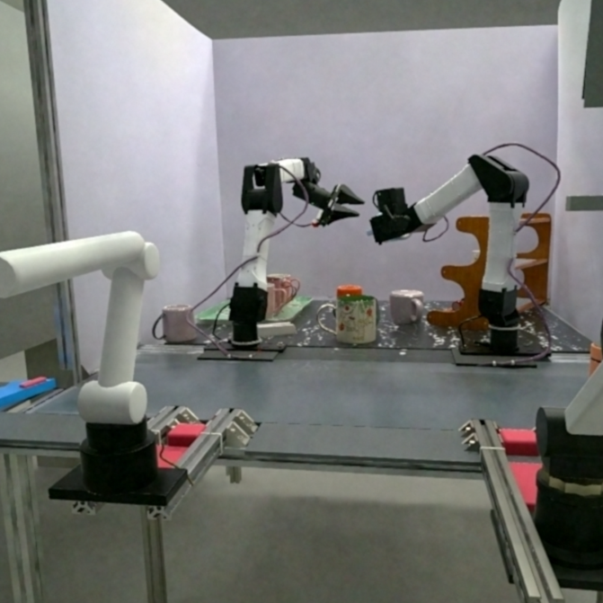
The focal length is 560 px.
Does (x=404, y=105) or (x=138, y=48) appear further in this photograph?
(x=404, y=105)

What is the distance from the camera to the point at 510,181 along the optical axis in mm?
1179

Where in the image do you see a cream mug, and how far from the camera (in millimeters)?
(348,319), 1424 millimeters

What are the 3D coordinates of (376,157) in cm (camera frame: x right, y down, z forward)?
(27.0, -51.4, 202.4)

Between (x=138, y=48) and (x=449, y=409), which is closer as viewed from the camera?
(x=449, y=409)

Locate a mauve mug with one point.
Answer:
[407, 311]

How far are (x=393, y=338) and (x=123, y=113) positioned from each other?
901 millimetres

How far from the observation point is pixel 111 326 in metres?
0.66

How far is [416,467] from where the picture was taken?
2.689 feet

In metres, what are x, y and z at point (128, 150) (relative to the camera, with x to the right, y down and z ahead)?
(-0.445, -0.389, 1.478)

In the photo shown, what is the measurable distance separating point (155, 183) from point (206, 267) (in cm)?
43.4

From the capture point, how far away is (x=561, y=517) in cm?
55.3

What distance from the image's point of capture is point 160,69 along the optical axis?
168.3cm

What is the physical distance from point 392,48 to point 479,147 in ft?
1.49

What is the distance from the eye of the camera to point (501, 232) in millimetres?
1231

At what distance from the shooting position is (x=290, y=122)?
2.05 meters

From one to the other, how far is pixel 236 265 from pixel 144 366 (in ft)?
3.12

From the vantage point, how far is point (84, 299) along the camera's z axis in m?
1.26

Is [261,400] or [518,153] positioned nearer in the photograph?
[261,400]
